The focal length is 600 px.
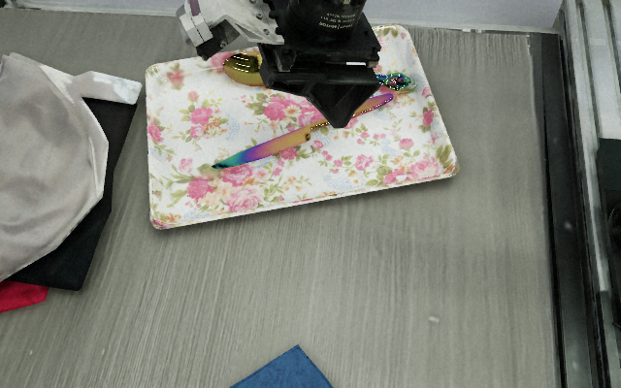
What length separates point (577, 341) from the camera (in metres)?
0.505

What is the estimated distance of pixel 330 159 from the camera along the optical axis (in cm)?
60.2

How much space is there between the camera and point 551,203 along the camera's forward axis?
58.0cm

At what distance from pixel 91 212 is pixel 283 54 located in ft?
0.825

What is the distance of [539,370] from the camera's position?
48.3 centimetres

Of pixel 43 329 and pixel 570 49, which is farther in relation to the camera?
pixel 570 49

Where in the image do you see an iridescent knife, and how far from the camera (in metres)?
[256, 151], 0.610 metres

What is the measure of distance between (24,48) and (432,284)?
21.84 inches

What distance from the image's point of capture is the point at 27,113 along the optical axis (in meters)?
0.595

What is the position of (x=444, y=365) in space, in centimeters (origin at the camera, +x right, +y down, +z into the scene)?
(11.0, 14.0, 48.9)

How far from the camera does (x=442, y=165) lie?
58.5 centimetres

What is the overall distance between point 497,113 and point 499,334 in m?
0.239

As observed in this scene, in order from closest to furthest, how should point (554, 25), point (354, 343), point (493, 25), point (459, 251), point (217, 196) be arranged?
point (354, 343), point (459, 251), point (217, 196), point (493, 25), point (554, 25)

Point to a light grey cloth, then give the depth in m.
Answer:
(92, 82), 0.654 m

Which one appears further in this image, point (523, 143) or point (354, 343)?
point (523, 143)

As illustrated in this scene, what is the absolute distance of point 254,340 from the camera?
51.0cm

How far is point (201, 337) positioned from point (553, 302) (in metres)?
0.303

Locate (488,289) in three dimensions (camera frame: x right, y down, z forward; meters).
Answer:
(0.155, 0.083, 0.522)

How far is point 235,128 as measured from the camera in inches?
24.85

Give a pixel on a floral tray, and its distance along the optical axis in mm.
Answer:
(366, 157), 601 mm
